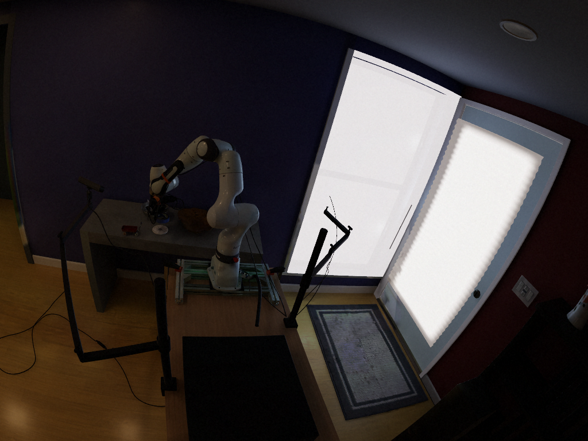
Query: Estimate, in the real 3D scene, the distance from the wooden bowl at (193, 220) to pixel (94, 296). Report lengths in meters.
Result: 0.96
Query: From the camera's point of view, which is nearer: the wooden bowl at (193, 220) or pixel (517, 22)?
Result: pixel (517, 22)
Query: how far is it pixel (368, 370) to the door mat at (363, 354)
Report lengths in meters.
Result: 0.16
